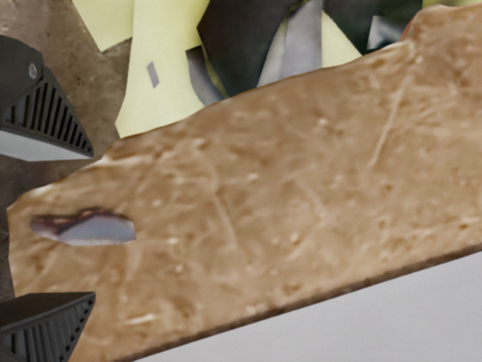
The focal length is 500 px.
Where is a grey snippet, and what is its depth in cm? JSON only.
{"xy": [152, 72], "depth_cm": 94.1}
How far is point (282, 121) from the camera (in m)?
0.268
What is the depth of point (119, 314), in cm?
26.0
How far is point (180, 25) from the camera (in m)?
0.956
